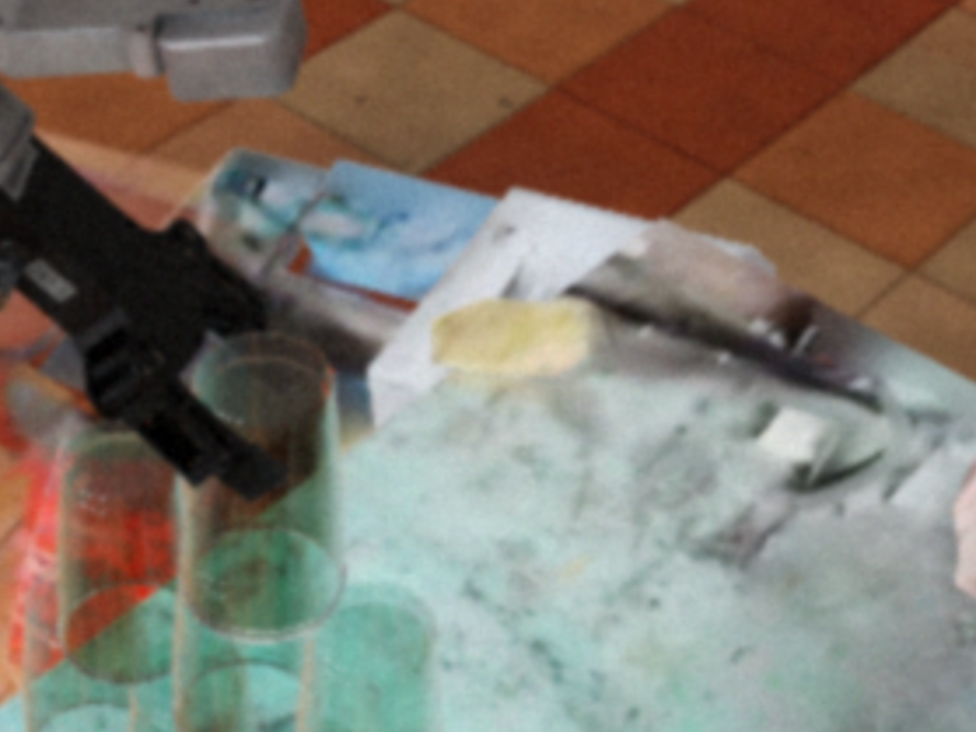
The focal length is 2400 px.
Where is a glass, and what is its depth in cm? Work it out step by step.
Location: (271, 387)
Opposite edges: (264, 333), (264, 643)
Size in pixels = 643 - 333 = 310 px
Physical size ≈ 12.4 cm
Distance from the camera = focal length × physical size / size in pixels = 2400 × 12.4 / 310 = 96.0 cm
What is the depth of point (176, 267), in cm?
88.3
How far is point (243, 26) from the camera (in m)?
0.779
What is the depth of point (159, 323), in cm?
85.7
